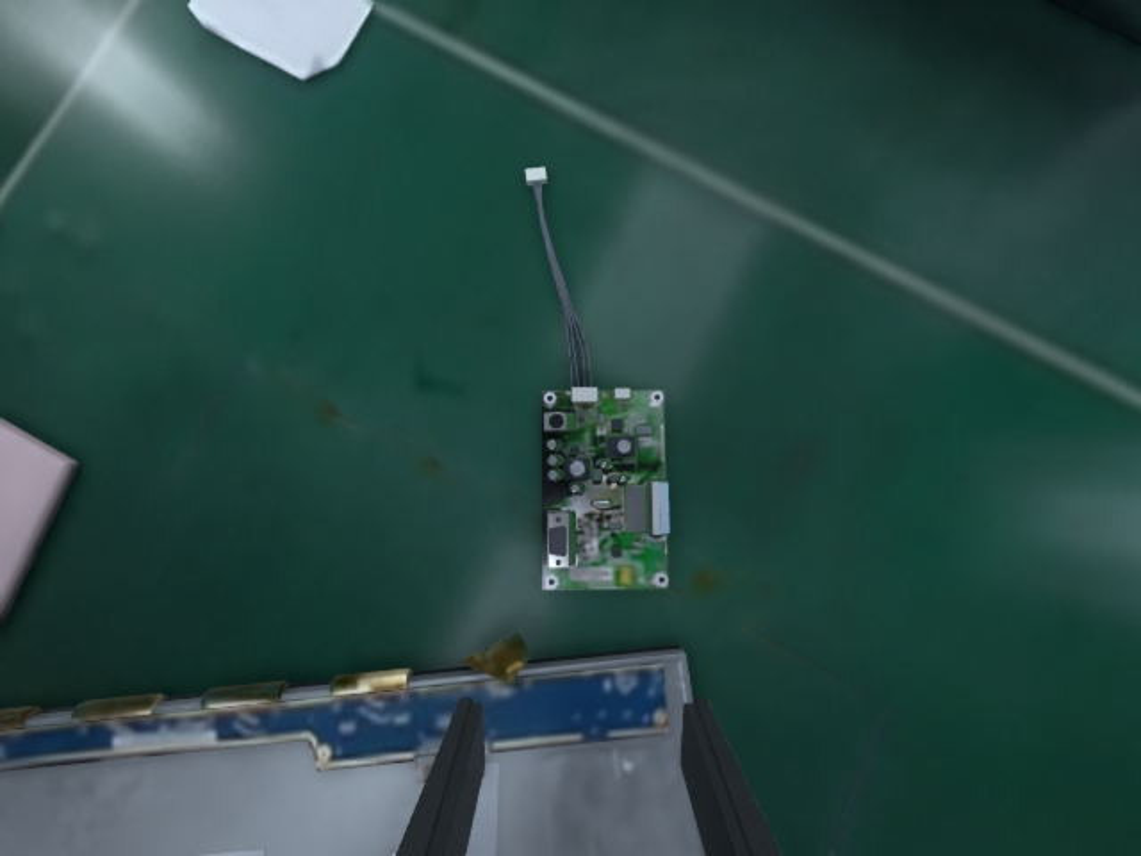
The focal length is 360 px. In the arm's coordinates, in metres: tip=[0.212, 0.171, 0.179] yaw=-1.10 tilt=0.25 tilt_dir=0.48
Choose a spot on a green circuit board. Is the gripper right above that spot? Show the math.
Green circuit board: pixel (591, 537)
Going straight down, the gripper lands at: (577, 602)
Error right in the picture: about 0.007 m
Error up in the picture: about 0.037 m
Picture right, in the arm's axes = (cos(yaw), sin(yaw)) = (cos(-1.10), sin(-1.10)) = (0.454, -0.891)
Picture up, in the arm's axes = (-sin(yaw), cos(yaw)) = (0.891, 0.454)
Move = error right * picture right + error up * picture up = 0.007 * (0.454, -0.891) + 0.037 * (0.891, 0.454) = (0.036, 0.011) m
Target = tip + move = (0.212, 0.171) + (0.036, 0.011) = (0.248, 0.182) m
Distance to move = sqrt(0.036^2 + 0.011^2) = 0.038 m
Lined up (within 0.02 m)? 0.038 >= 0.02, so no
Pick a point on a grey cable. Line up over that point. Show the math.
Grey cable: pixel (533, 177)
Going straight down, the gripper lands at: (577, 602)
Error right in the picture: about -0.027 m
Error up in the picture: about 0.254 m
Picture right, in the arm's axes = (cos(yaw), sin(yaw)) = (cos(-1.10), sin(-1.10)) = (0.454, -0.891)
Picture up, in the arm's axes = (-sin(yaw), cos(yaw)) = (0.891, 0.454)
Move = error right * picture right + error up * picture up = -0.027 * (0.454, -0.891) + 0.254 * (0.891, 0.454) = (0.214, 0.139) m
Target = tip + move = (0.212, 0.171) + (0.214, 0.139) = (0.426, 0.310) m
Distance to move = sqrt(0.214^2 + 0.139^2) = 0.255 m
Lined up already (within 0.02 m)? 0.255 >= 0.02, so no
